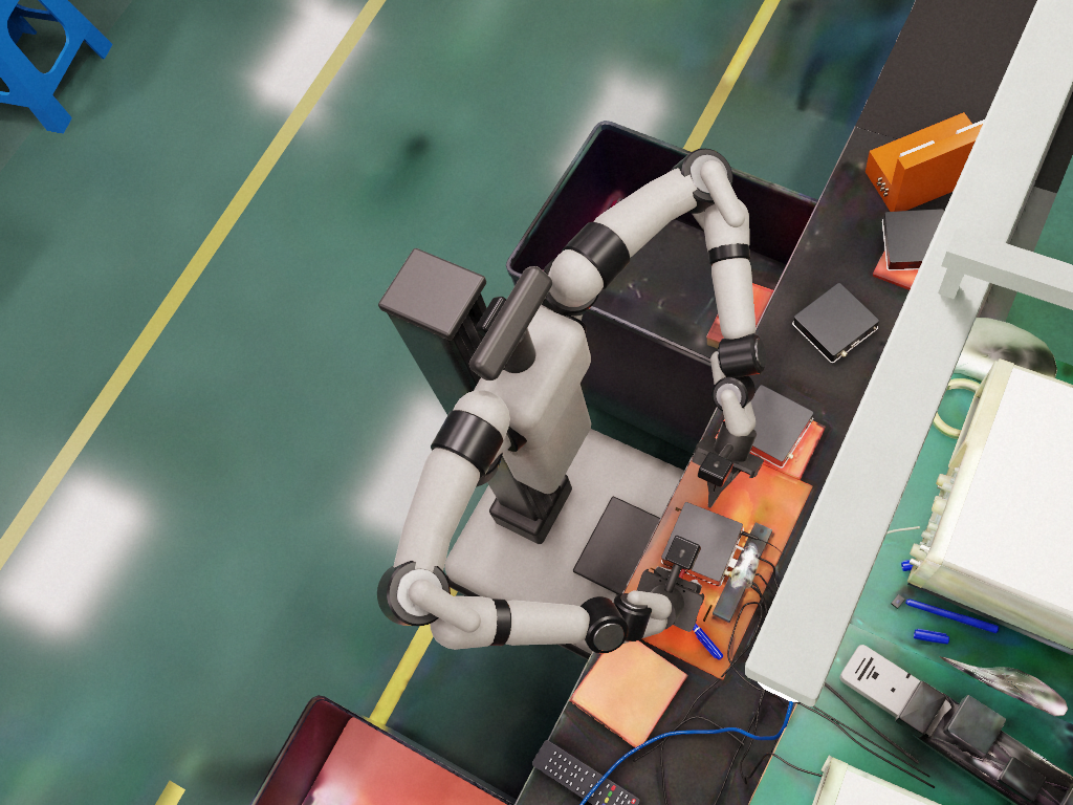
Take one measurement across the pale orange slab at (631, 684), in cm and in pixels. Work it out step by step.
Actual size ≈ 14.1 cm
Opposite edges: (604, 725), (654, 652)
Size in the image = sqrt((654 - 604)^2 + (725 - 652)^2) = 88 px
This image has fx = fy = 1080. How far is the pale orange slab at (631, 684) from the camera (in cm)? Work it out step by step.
Distance from the camera = focal length * actual size / size in the image = 1080 * 14.1 / 88 = 173.0 cm
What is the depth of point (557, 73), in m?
3.27
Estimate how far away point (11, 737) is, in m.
2.70
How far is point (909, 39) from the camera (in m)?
2.16
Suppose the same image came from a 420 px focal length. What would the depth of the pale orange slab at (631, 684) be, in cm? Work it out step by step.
Distance from the camera = focal length * actual size / size in the image = 420 * 14.1 / 88 = 67.3 cm
